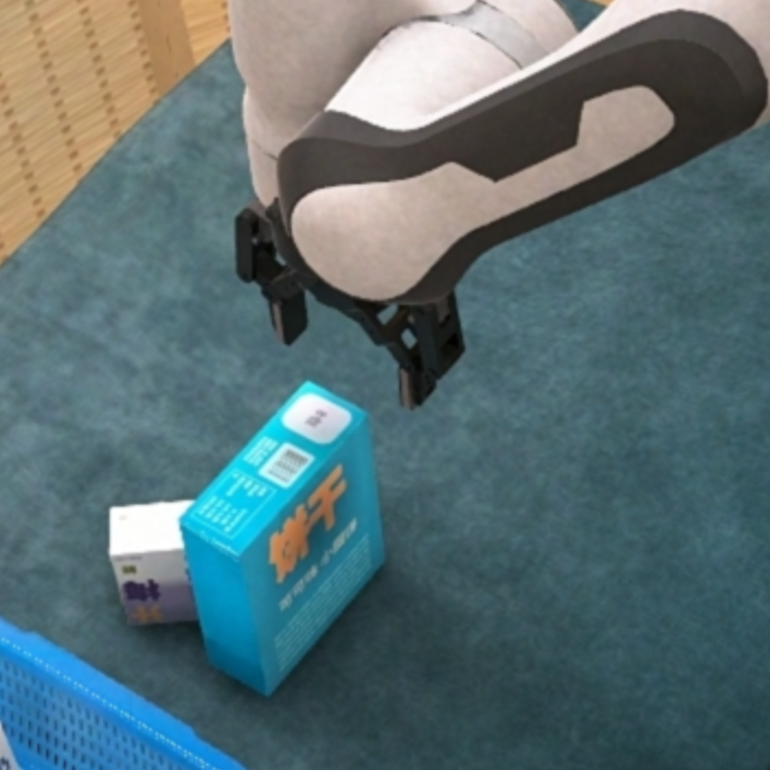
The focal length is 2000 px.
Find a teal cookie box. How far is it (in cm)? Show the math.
Position in the image: (277, 507)
Edges: (201, 632), (370, 436)
Size in pixels = √((370 - 201)² + (632 - 436)²) = 259 px
True size ≈ 17.2 cm
Distance = focal length · true size / size in pixels = 2000 · 17.2 / 259 = 132.8 cm
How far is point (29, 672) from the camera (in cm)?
125.9
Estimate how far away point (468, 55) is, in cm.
91.3
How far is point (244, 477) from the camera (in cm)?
125.6
